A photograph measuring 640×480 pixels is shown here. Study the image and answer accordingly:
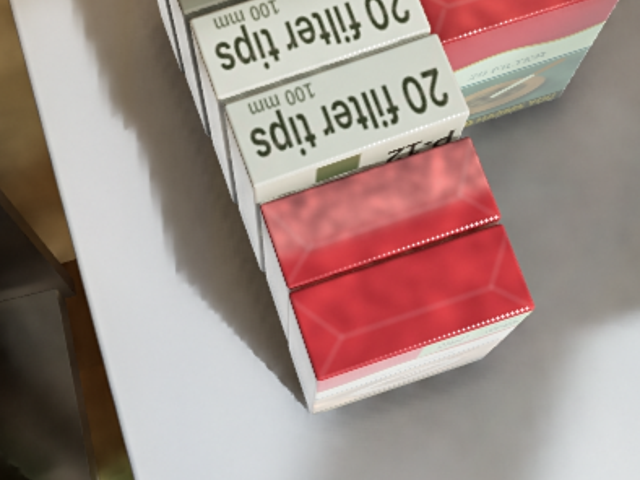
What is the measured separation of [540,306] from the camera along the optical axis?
398 millimetres

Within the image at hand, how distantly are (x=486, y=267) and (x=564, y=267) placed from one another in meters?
0.097

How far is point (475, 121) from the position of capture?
407 millimetres

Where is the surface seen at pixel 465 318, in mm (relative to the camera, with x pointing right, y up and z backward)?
(35, -19, -308)

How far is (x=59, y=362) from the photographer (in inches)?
48.76

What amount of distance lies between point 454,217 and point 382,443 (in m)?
0.101

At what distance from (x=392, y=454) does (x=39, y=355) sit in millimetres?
902

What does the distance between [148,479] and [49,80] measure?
13.1cm

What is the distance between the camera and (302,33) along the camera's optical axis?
0.310 meters

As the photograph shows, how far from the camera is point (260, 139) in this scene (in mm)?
303

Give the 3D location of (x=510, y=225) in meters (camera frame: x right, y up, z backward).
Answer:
(0.060, 0.005, -0.404)

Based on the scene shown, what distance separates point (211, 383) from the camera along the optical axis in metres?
0.391

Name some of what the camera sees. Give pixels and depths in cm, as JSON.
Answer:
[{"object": "white pack", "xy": [234, 56], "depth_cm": 30.8}]

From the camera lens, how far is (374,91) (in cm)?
30.7

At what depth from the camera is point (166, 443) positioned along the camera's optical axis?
387 mm
